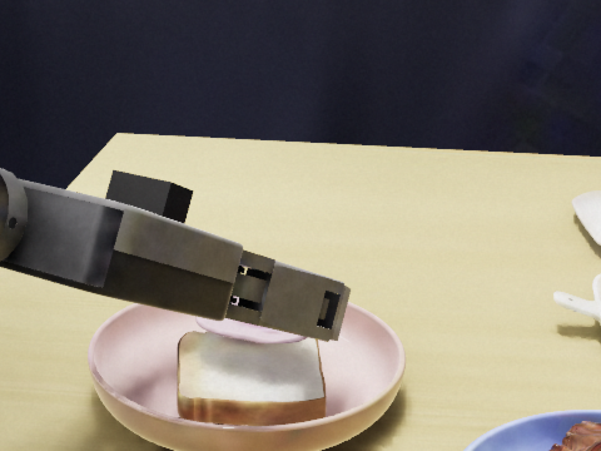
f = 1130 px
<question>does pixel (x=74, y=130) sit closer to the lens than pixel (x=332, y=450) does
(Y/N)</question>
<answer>N</answer>
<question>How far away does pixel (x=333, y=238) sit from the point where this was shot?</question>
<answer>roughly 102.9 centimetres</answer>
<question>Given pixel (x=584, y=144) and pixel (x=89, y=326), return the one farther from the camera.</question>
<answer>pixel (x=584, y=144)</answer>
